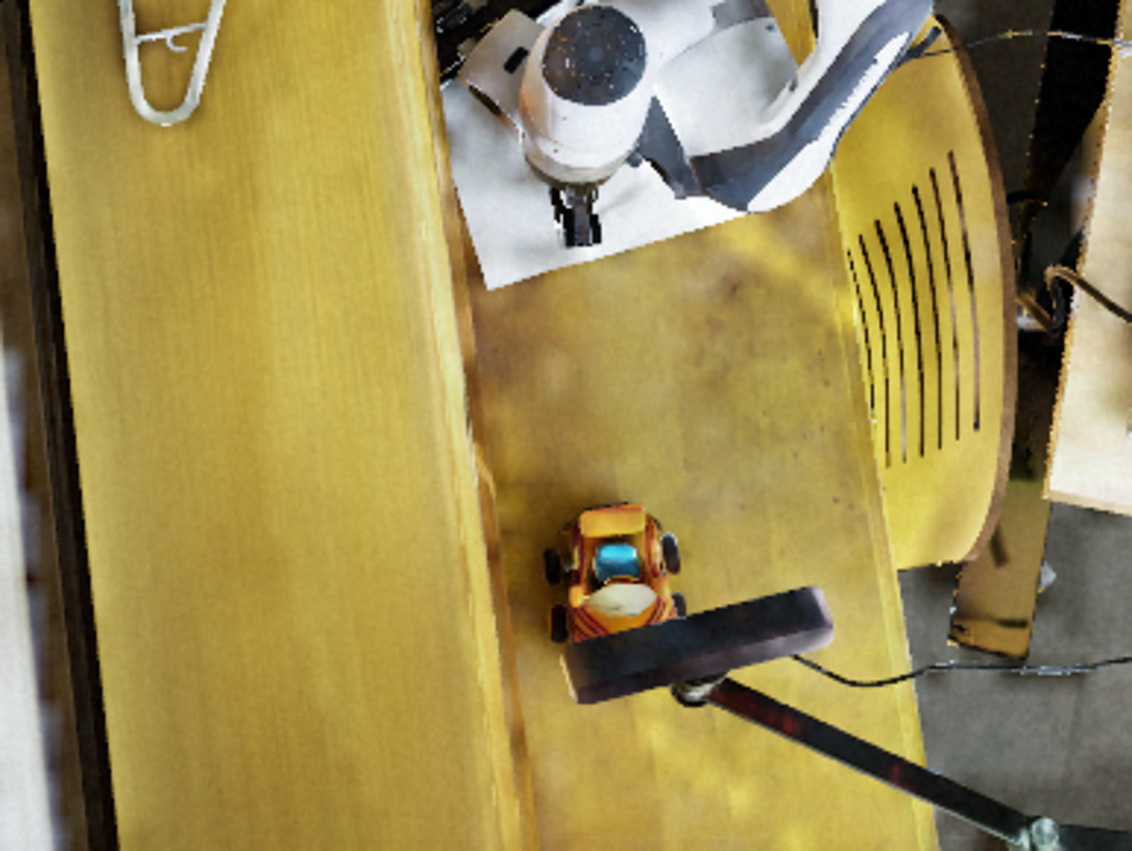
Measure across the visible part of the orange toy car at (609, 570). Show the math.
Real span: about 9.7 cm
Edge pixels: (546, 578), (679, 562)
Apparent span = sqrt((679 - 546)^2 + (578 - 562)^2) = 134 px
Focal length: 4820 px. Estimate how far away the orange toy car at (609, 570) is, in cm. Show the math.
Distance = focal length * real span / apparent span = 4820 * 9.7 / 134 = 348.9 cm
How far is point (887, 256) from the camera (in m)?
3.77
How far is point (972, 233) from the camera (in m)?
3.60
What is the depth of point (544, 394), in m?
3.52
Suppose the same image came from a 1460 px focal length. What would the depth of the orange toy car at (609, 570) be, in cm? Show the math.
Distance = focal length * real span / apparent span = 1460 * 9.7 / 134 = 105.7 cm
